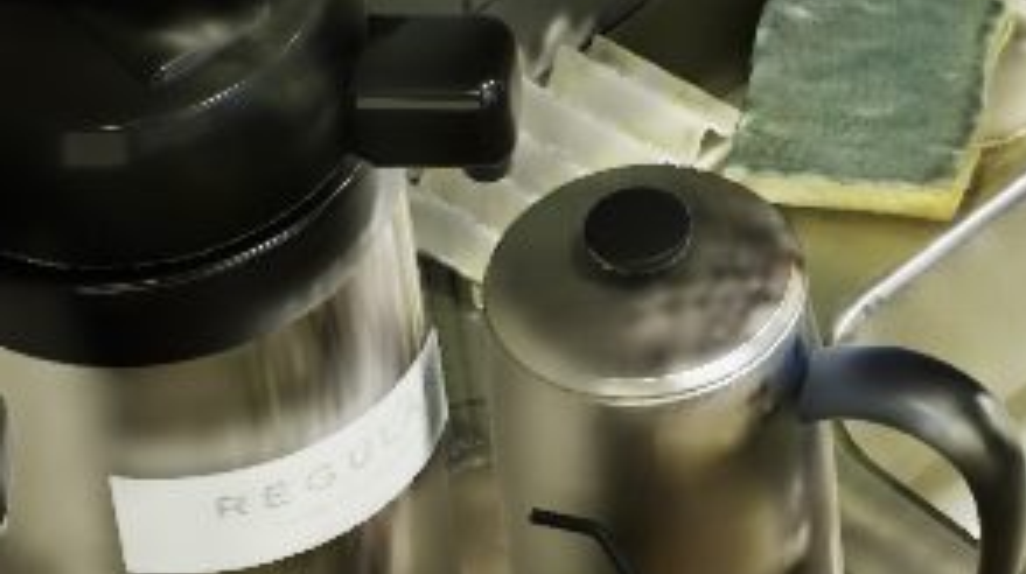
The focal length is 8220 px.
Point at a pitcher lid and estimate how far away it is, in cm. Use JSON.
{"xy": [611, 313], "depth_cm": 243.7}
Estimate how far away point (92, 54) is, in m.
2.29
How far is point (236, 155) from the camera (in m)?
2.28
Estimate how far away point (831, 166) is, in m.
2.75
